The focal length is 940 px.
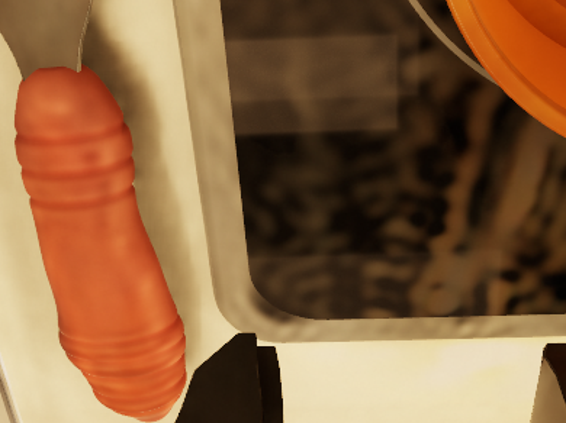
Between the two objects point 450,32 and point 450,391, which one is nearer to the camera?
point 450,32

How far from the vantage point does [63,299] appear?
175 millimetres

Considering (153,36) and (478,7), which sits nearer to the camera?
(478,7)

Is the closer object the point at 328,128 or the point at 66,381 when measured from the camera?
the point at 328,128

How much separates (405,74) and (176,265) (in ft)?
0.202

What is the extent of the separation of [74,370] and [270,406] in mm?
91

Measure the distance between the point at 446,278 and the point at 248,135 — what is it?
0.049 metres

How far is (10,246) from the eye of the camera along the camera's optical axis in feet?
0.614

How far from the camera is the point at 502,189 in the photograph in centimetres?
17.1

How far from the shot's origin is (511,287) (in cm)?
18.4

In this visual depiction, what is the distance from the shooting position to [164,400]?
0.190m

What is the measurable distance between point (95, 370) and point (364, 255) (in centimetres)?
5.7

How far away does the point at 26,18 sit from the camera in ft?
0.500

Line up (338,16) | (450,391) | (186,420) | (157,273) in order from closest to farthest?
(186,420)
(338,16)
(157,273)
(450,391)

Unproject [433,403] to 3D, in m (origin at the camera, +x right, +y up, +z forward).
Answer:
(0.033, -0.043, 0.208)

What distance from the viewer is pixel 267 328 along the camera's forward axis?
19.1cm

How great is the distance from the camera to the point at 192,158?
0.573 ft

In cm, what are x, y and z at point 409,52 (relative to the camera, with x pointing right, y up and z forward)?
(2.1, 2.7, 15.7)

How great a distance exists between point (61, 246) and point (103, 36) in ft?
0.122

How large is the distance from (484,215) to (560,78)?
0.040 metres

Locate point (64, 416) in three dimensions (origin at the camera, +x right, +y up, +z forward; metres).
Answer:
(-0.049, -0.046, 0.213)

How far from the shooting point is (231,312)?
18.9cm

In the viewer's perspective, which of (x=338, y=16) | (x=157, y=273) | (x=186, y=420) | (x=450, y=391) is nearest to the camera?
(x=186, y=420)
